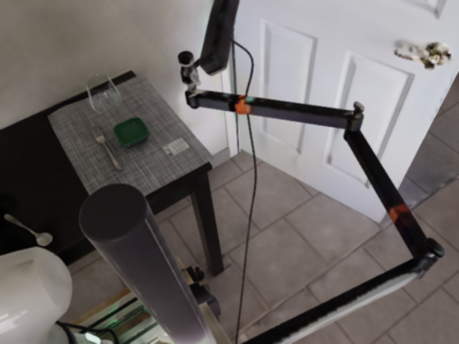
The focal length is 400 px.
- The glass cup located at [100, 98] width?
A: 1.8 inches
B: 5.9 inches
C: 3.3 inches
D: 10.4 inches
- C
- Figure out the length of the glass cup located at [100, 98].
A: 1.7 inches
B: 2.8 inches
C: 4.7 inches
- C
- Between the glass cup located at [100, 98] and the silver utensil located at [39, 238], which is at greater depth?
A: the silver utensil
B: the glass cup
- B
